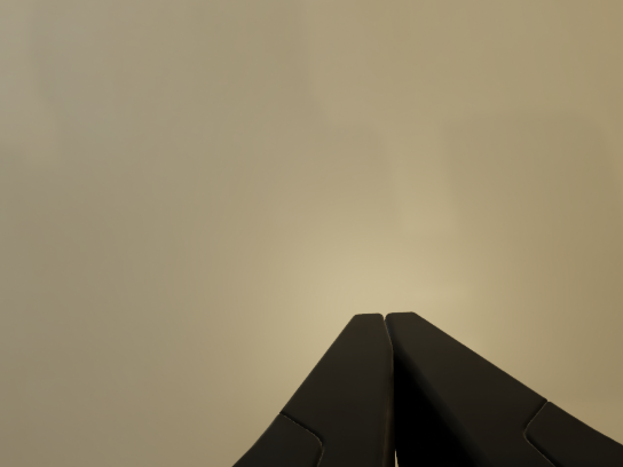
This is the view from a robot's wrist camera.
The 3D distance between pixel x=507, y=24 and pixel x=430, y=353 comes to 0.178 meters.
From the viewpoint of this photo, pixel x=507, y=24 is 0.245 meters away.
Checking pixel x=229, y=136 against pixel x=430, y=353, the one with less depth is pixel x=430, y=353.
